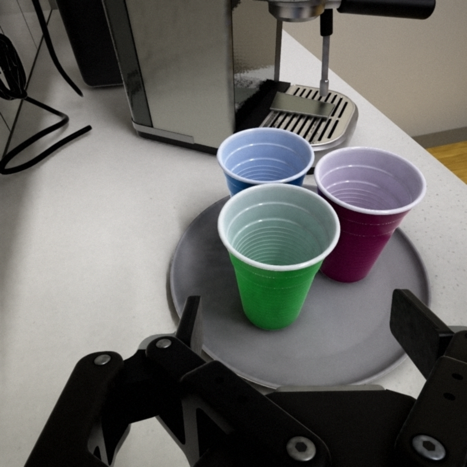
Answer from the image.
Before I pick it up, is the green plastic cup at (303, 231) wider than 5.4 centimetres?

yes

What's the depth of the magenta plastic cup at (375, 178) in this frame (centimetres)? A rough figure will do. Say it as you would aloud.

thirty-four centimetres

